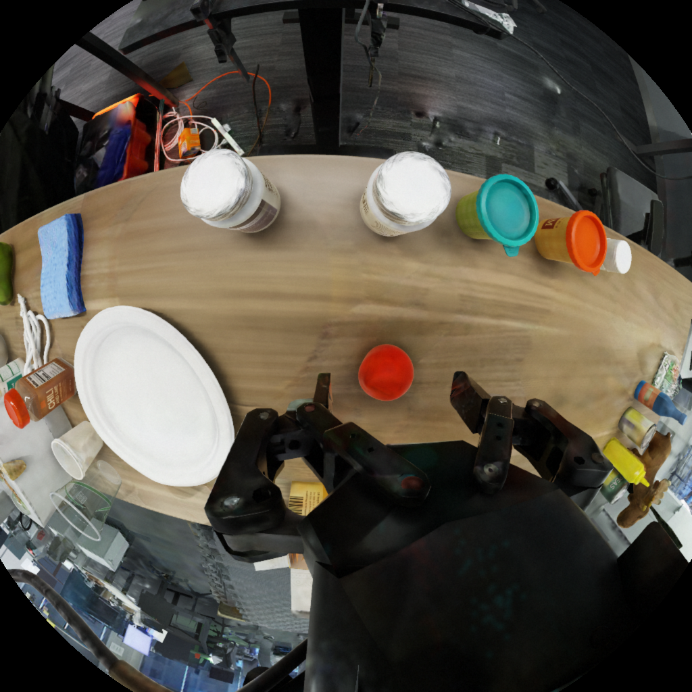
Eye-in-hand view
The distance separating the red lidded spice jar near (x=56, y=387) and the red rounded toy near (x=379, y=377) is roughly 36.7 centimetres.
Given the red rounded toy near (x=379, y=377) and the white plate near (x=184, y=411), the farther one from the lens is the white plate.
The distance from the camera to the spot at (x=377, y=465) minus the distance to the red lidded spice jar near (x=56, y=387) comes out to -12.4 centimetres.
